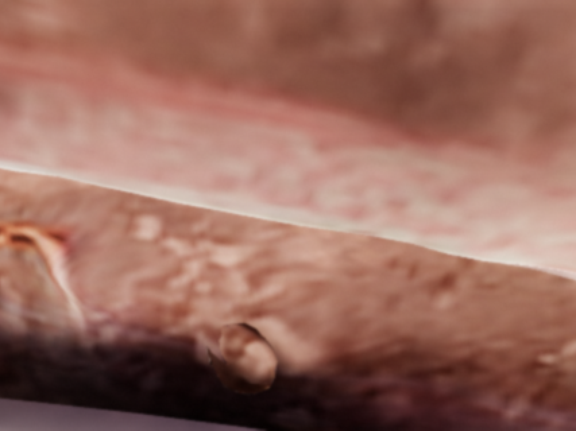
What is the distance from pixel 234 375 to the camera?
0.147m

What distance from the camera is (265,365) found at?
0.466 ft

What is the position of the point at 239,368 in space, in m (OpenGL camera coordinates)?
(-0.018, -0.056, -0.144)

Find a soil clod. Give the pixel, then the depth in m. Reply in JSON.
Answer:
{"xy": [258, 365], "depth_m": 0.142}

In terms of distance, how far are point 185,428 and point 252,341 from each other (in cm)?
3.4

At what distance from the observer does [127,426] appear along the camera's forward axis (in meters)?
0.125

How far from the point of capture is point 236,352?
144mm

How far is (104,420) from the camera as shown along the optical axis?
0.125 metres

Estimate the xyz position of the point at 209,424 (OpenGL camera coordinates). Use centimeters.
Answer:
(-2.5, -6.7, -12.7)

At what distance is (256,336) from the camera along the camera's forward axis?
0.474 ft

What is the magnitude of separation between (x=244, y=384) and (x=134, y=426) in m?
0.039

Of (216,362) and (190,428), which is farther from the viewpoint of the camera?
(216,362)

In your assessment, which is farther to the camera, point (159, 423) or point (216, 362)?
point (216, 362)

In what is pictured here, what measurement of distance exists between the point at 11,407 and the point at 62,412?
0.016m

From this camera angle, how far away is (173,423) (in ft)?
0.414

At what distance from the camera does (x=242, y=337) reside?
144 mm
